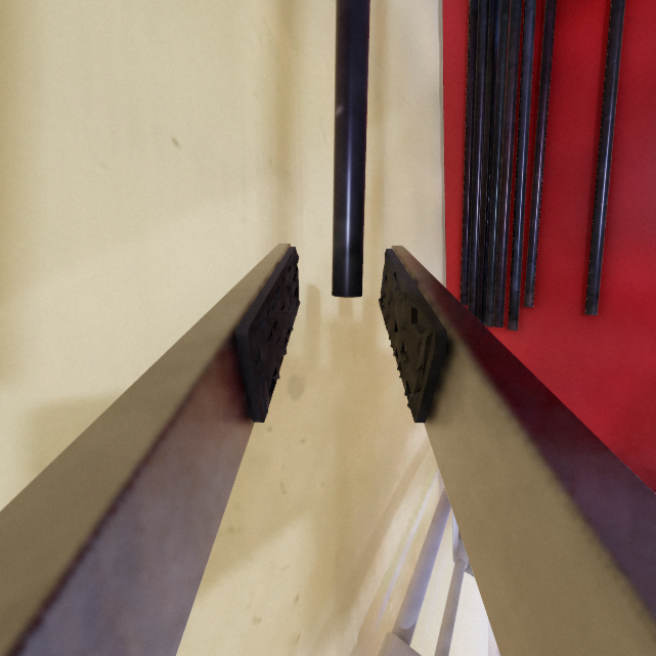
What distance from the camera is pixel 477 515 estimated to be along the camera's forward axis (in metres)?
0.034

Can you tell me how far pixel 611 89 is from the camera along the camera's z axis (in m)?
0.228

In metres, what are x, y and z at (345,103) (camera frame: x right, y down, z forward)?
(0.005, -0.064, 0.066)

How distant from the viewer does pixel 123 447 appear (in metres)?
0.025

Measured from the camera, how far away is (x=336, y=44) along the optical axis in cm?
6.5

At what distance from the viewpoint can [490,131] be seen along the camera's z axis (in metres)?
0.299

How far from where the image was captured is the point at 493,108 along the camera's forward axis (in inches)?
11.48

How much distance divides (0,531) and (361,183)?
84mm

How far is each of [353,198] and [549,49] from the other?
0.416 meters

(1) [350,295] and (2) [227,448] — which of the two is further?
(1) [350,295]

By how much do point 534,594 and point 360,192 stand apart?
81 mm

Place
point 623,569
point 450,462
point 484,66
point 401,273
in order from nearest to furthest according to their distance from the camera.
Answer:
point 623,569 → point 450,462 → point 401,273 → point 484,66

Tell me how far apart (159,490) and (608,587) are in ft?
0.115

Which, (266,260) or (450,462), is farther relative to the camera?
(266,260)

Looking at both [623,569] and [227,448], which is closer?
[623,569]

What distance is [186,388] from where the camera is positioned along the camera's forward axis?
0.031 meters

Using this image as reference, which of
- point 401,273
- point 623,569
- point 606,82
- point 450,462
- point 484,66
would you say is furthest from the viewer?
point 484,66

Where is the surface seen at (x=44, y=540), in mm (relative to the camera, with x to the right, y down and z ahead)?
(-18, 14, 20)

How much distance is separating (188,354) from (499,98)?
1.497 feet

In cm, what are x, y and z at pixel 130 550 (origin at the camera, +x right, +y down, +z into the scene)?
(-1.5, 1.7, 2.4)

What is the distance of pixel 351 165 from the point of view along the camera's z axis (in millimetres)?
70

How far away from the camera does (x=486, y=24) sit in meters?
0.274

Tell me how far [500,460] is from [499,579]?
0.013 meters
